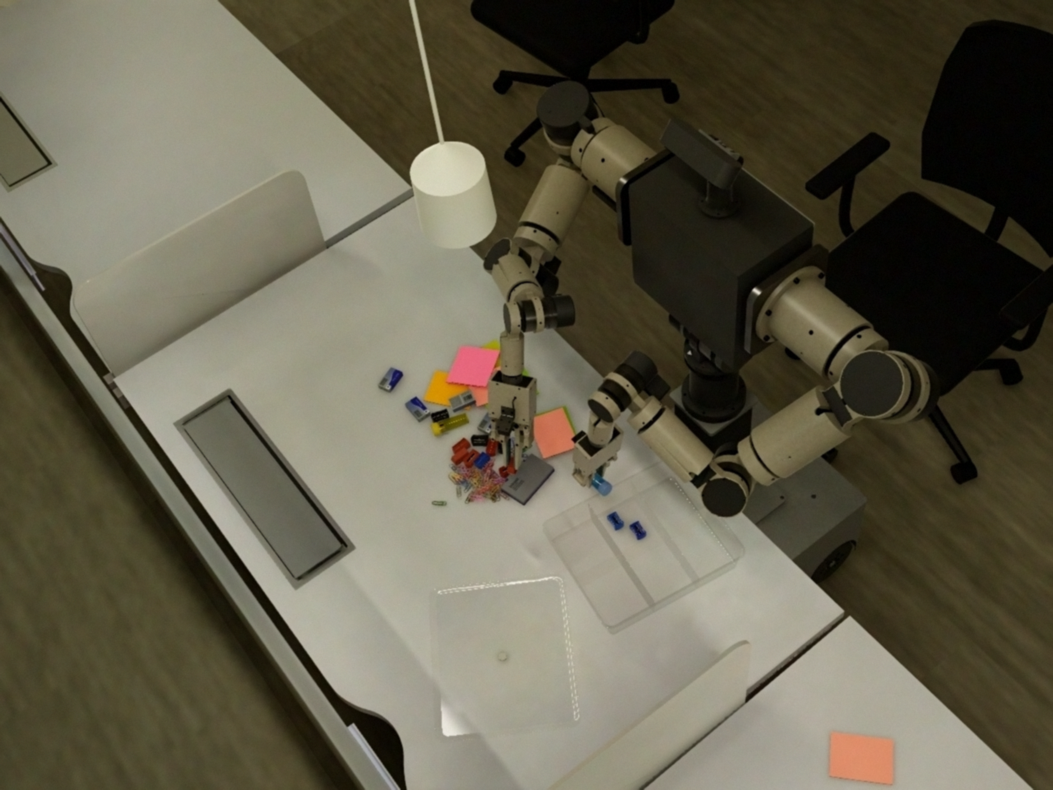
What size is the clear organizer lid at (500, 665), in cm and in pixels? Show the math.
True span ≈ 29.7 cm
Edges: (491, 580), (508, 735)
Apparent span = √((508 − 491)² + (735 − 580)²) = 156 px
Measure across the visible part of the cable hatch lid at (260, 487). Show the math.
True span ≈ 10.7 cm
Edges: (240, 503), (283, 471)
Apparent span = √((283 − 240)² + (503 − 471)²) = 54 px
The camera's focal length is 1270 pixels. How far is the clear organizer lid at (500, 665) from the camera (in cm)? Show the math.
Distance = focal length × true span / apparent span = 1270 × 29.7 / 156 = 241.8 cm
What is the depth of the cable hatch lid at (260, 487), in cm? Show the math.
Distance = focal length × true span / apparent span = 1270 × 10.7 / 54 = 251.6 cm
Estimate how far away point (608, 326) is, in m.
3.705
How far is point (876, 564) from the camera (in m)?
3.187
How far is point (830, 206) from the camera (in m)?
3.881
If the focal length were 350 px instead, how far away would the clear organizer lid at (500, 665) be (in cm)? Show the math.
Distance = focal length × true span / apparent span = 350 × 29.7 / 156 = 66.6 cm
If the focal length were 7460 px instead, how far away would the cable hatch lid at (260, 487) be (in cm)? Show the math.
Distance = focal length × true span / apparent span = 7460 × 10.7 / 54 = 1478.2 cm
